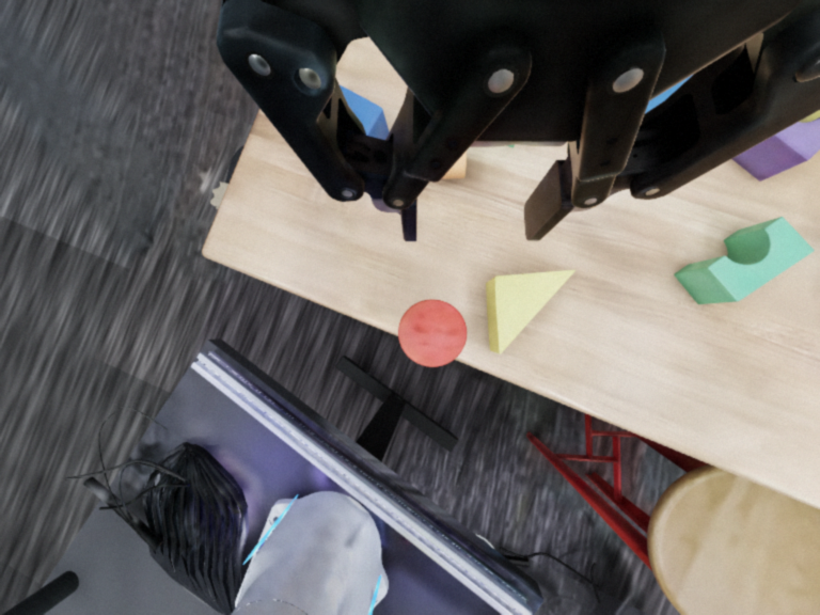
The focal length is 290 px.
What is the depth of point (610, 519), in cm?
68.8
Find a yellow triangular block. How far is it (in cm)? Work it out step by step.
Position in the image: (536, 290)
Edges: (494, 276), (536, 313)
Apparent size = √((536 - 494)² + (313 - 276)²) = 56 px
Actual size ≈ 5.0 cm
Depth = focal length · actual size / apparent size = 290 · 5.0 / 56 = 25.9 cm
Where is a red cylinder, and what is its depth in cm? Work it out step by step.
Position in the image: (422, 331)
Edges: (432, 298), (432, 367)
Apparent size = 367 - 298 = 69 px
Actual size ≈ 3.7 cm
Depth = focal length · actual size / apparent size = 290 · 3.7 / 69 = 15.6 cm
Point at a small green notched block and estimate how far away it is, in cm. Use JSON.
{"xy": [781, 252], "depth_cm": 24.3}
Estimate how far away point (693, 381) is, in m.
0.279
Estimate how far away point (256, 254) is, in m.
0.335
